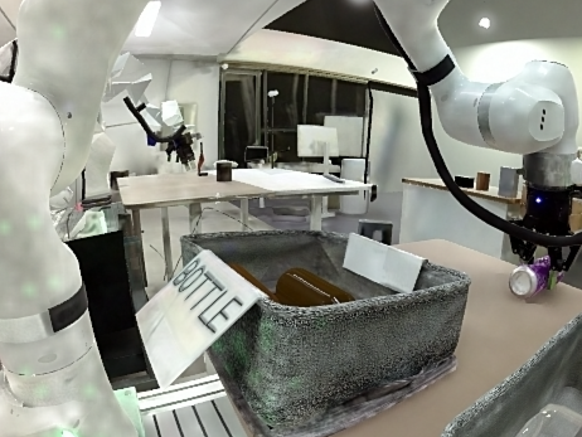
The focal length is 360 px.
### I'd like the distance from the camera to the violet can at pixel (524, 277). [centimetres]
Approximately 45.8 centimeters.

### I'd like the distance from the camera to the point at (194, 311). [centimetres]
Approximately 25.3 centimeters.

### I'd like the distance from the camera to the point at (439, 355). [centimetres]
Approximately 30.8 centimeters.

